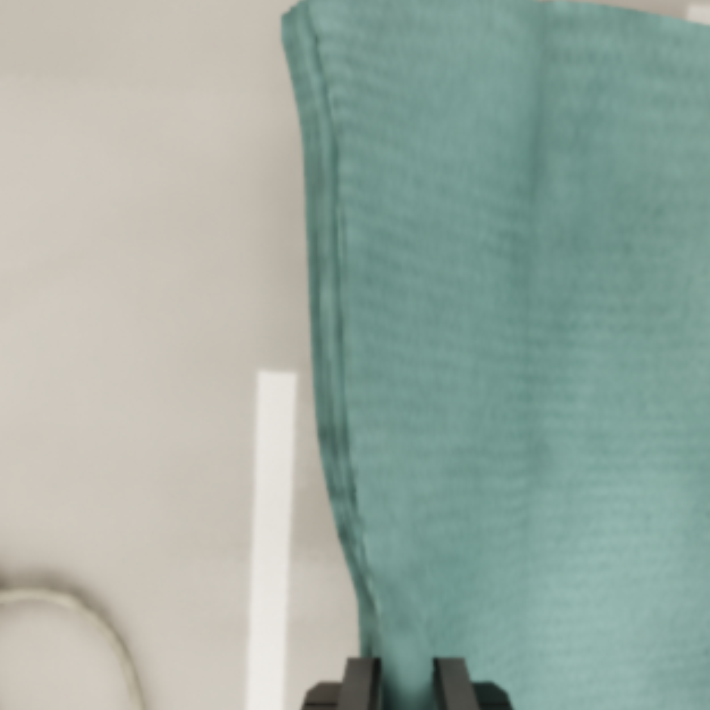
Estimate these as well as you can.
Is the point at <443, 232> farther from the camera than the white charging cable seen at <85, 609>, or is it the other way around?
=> The white charging cable seen at <85, 609>
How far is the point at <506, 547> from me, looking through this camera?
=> 19.1 centimeters
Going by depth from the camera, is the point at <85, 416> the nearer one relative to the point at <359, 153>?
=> No
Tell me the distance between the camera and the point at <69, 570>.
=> 24.0 centimeters
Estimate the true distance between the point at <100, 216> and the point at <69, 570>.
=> 10.3 centimeters
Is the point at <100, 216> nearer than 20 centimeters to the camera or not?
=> No
